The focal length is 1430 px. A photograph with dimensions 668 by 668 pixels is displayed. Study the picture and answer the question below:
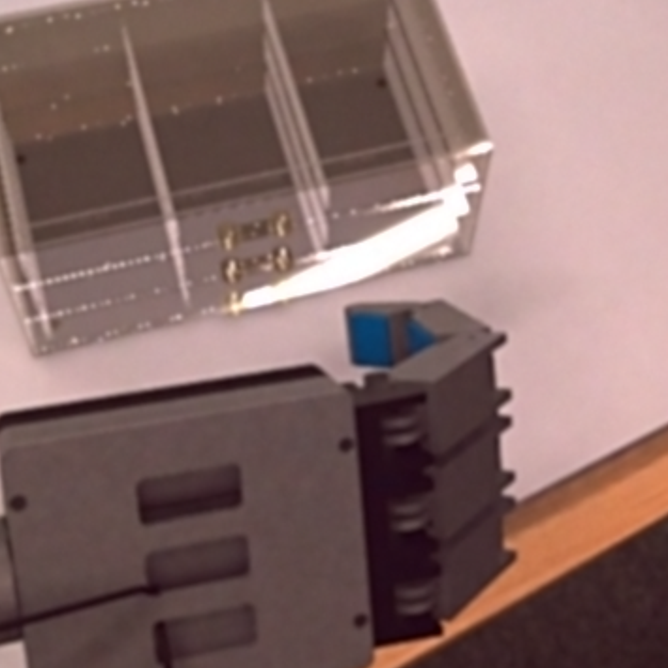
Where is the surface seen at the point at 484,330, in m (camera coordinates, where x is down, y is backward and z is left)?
(-0.001, -0.542, -0.057)

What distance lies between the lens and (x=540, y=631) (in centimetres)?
132.2

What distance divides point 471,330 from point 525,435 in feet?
0.604

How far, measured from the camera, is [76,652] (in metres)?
0.458

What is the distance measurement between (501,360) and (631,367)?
0.067 meters

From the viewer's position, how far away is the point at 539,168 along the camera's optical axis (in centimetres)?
78.3

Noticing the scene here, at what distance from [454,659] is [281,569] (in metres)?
0.876

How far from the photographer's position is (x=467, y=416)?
50.8 centimetres

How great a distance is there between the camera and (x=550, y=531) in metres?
0.711

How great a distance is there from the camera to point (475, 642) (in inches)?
51.84

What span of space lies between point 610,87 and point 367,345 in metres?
0.297

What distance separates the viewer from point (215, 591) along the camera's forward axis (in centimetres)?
46.7

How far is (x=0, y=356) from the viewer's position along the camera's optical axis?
727 mm

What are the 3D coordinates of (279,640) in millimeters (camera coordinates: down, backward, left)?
(102, -477, 18)

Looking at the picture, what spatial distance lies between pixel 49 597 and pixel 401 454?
0.405 feet

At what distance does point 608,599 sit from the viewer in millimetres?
1337

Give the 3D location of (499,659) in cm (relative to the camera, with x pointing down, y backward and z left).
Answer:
(29.8, -131.0, -15.2)

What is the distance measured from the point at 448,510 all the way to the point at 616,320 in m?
0.274
